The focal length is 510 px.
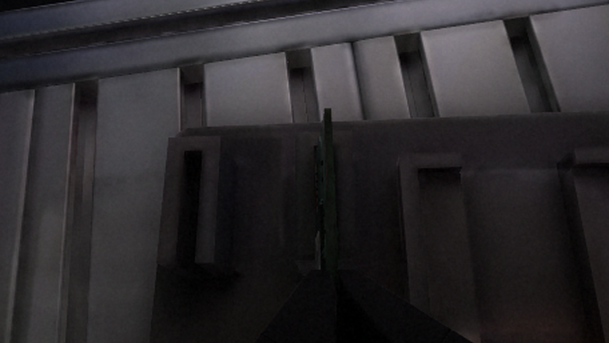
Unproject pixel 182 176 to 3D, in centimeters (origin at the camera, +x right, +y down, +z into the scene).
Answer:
(-3.3, 0.1, 13.9)

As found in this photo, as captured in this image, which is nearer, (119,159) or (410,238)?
(410,238)

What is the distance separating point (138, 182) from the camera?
17.5 cm

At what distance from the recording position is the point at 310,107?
19.2cm

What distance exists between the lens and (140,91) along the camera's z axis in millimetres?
187

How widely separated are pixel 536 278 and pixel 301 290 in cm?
8.4

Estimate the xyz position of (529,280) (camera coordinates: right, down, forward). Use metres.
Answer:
(0.063, 0.030, 0.145)

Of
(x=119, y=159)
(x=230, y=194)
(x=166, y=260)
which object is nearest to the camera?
(x=166, y=260)

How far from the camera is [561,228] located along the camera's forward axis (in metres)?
0.149

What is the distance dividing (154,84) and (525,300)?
0.142 m

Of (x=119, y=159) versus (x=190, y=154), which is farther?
(x=119, y=159)

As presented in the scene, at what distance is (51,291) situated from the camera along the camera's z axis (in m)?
0.165

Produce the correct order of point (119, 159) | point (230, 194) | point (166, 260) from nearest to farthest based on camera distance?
point (166, 260), point (230, 194), point (119, 159)

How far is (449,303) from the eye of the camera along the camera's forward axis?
13.6 cm

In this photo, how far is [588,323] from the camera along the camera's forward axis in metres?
0.138

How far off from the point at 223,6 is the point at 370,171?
0.090 meters

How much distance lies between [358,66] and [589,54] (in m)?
0.079

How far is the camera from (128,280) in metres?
0.164

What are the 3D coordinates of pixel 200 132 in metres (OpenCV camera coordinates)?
(-0.034, -0.013, 0.170)

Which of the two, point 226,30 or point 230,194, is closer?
point 230,194

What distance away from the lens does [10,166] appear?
0.597ft

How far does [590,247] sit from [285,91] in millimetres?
106

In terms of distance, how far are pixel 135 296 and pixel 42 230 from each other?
1.63 inches
